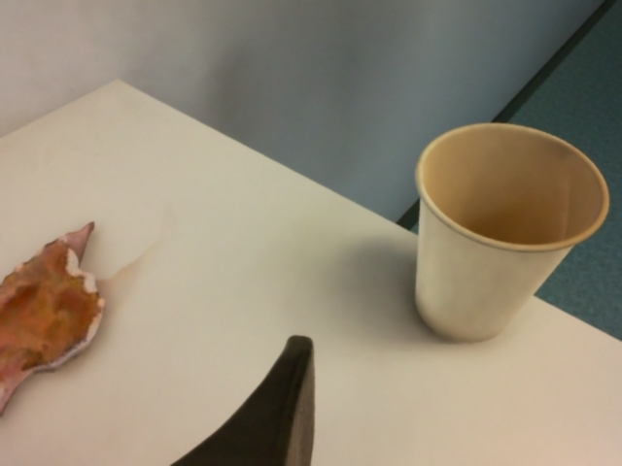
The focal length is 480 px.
<question>What's the distance from my viewpoint to the ragged reddish-brown scrap @ x=33, y=331, in millimeters?</question>
<answer>229 mm</answer>
<question>camera to the spot at x=57, y=51 distance pls
Answer in millimeters.</question>
<answer>372 mm</answer>
<question>need distance the paper cup @ x=472, y=258 to the ragged reddish-brown scrap @ x=33, y=331
Answer in millimeters.</question>
<answer>203 mm</answer>
<question>is the spot at x=305, y=208 behind the paper cup @ x=472, y=258 depth-wise
Answer yes or no.</question>
<answer>yes</answer>
<question>Is the gap between the camera and the spot at x=440, y=215 smaller than 74 mm? Answer yes or no.</question>
<answer>no</answer>
